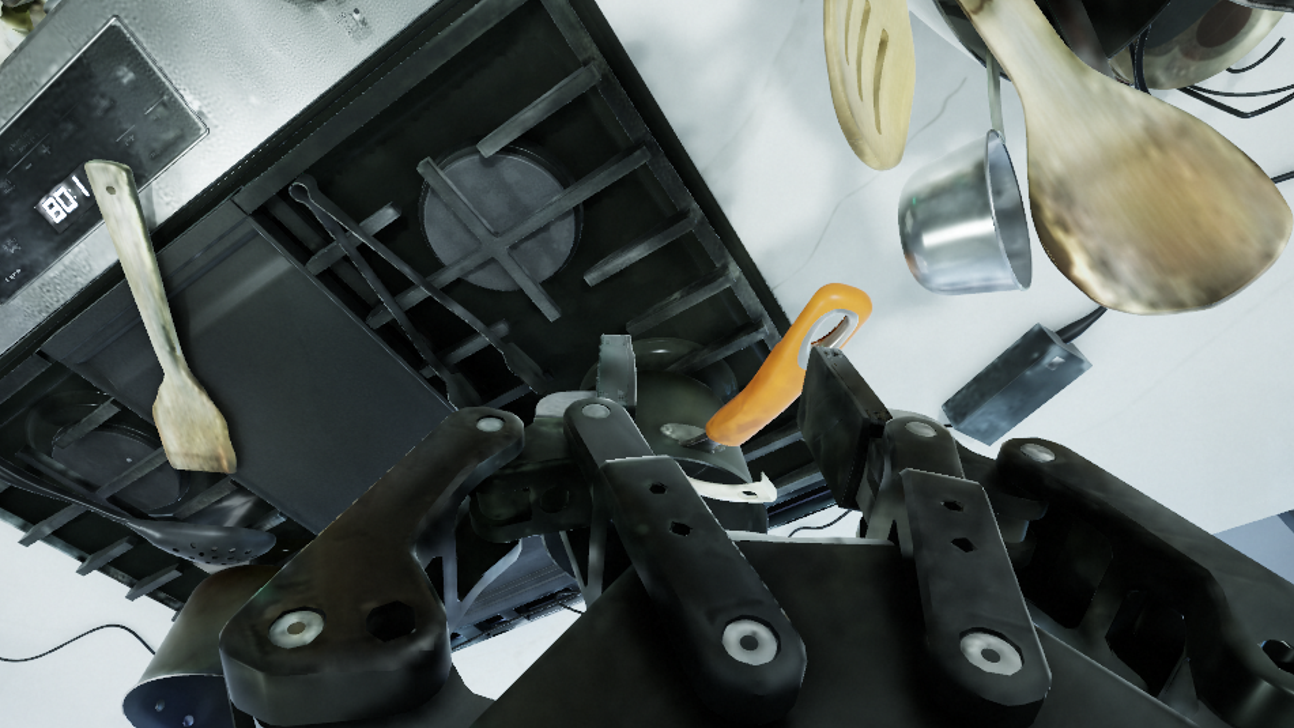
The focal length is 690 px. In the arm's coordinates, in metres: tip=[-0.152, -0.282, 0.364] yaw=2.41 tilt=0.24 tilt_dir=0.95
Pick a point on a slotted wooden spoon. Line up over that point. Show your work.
Slotted wooden spoon: at (867, 106)
Spot straight below the gripper: (639, 30)
Offset right in the picture ≈ 0.051 m
Offset up in the picture ≈ 0.042 m, ignoring height (the point only appears below the landing spot because of the viewpoint)
Picture right, in the arm's axes = (cos(yaw), sin(yaw)) = (cos(2.41), sin(2.41)) = (-0.744, 0.668)
Picture up, in the arm's axes = (-sin(yaw), cos(yaw)) = (-0.668, -0.744)
Move = offset right · picture right + offset up · picture up = 0.051 · (-0.744, 0.668) + 0.042 · (-0.668, -0.744) = (-0.066, 0.003) m
Goal = tip + move = (-0.152, -0.282) + (-0.066, 0.003) = (-0.218, -0.279) m
Length of the move = √((-0.066)² + 0.003²) = 0.066 m
Lined up before moving (within 0.02 m)? 0.066 ≥ 0.02, so no
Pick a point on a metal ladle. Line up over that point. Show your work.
Metal ladle: at (981, 230)
Spot straight below the gripper: (639, 30)
Offset right in the picture ≈ 0.119 m
Offset up in the picture ≈ -0.009 m
Picture right, in the arm's axes = (cos(yaw), sin(yaw)) = (cos(2.41), sin(2.41)) = (-0.744, 0.668)
Picture up, in the arm's axes = (-sin(yaw), cos(yaw)) = (-0.668, -0.744)
Move = offset right · picture right + offset up · picture up = 0.119 · (-0.744, 0.668) + (-0.009) · (-0.668, -0.744) = (-0.083, 0.086) m
Goal = tip + move = (-0.152, -0.282) + (-0.083, 0.086) = (-0.235, -0.196) m
Length of the move = √((-0.083)² + 0.086²) = 0.120 m
Lined up before moving (within 0.02 m)? 0.120 ≥ 0.02, so no
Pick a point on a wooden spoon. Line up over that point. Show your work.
Wooden spoon: at (1140, 222)
Spot straight below the gripper: (639, 30)
Offset right in the picture ≈ 0.163 m
Offset up in the picture ≈ 0.005 m, ignoring height (the point only appears below the landing spot because of the viewpoint)
Picture right, in the arm's axes = (cos(yaw), sin(yaw)) = (cos(2.41), sin(2.41)) = (-0.744, 0.668)
Picture up, in the arm's axes = (-sin(yaw), cos(yaw)) = (-0.668, -0.744)
Move = offset right · picture right + offset up · picture up = 0.163 · (-0.744, 0.668) + 0.005 · (-0.668, -0.744) = (-0.125, 0.105) m
Goal = tip + move = (-0.152, -0.282) + (-0.125, 0.105) = (-0.277, -0.177) m
Length of the move = √((-0.125)² + 0.105²) = 0.163 m
Lined up before moving (within 0.02 m)? 0.163 ≥ 0.02, so no
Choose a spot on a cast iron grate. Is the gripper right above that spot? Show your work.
Cast iron grate: at (467, 29)
Spot straight below the gripper: (639, 30)
Offset right in the picture ≈ -0.102 m
Offset up in the picture ≈ 0.003 m
Picture right, in the arm's axes = (cos(yaw), sin(yaw)) = (cos(2.41), sin(2.41)) = (-0.744, 0.668)
Picture up, in the arm's axes = (-sin(yaw), cos(yaw)) = (-0.668, -0.744)
Move = offset right · picture right + offset up · picture up = -0.102 · (-0.744, 0.668) + 0.003 · (-0.668, -0.744) = (0.074, -0.070) m
Goal = tip + move = (-0.152, -0.282) + (0.074, -0.070) = (-0.078, -0.352) m
Length of the move = √(0.074² + (-0.070)²) = 0.102 m
Lined up (within 0.02 m)? 0.102 ≥ 0.02, so no
